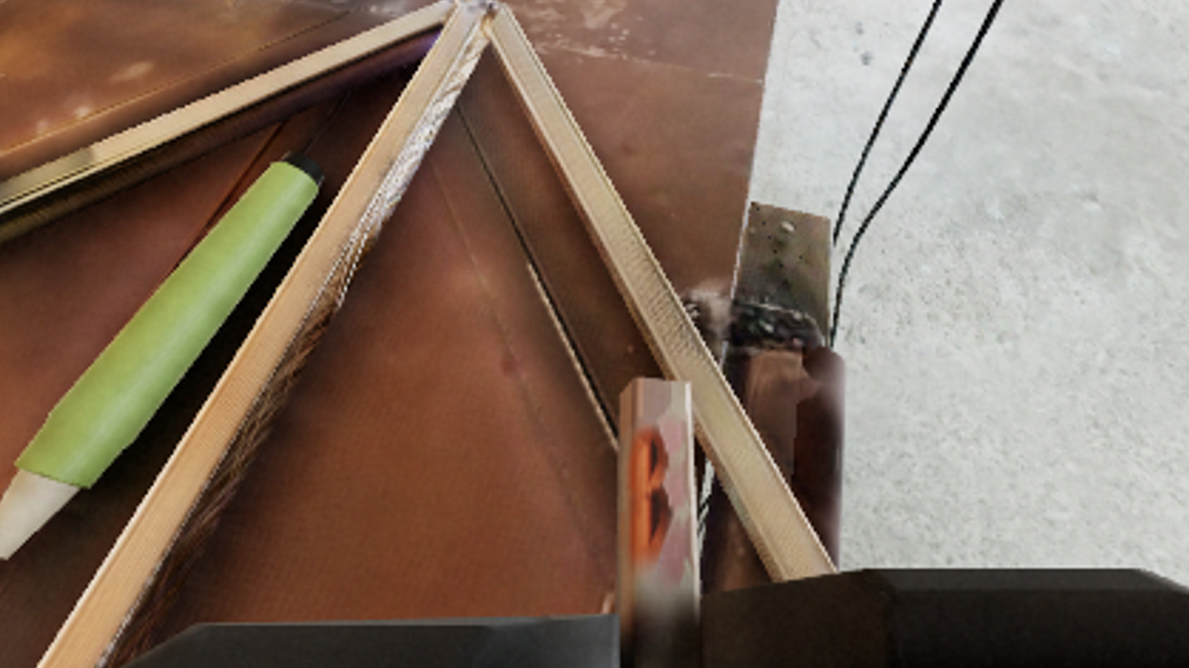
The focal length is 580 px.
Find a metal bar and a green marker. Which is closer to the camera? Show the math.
Metal bar: pixel (664, 490), depth ≈ 10.3 cm
Green marker: pixel (174, 325), depth ≈ 15.0 cm
Depths: 10.3 < 15.0
Closer: metal bar
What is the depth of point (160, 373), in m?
0.147
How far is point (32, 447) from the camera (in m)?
0.131
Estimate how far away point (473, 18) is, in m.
0.226
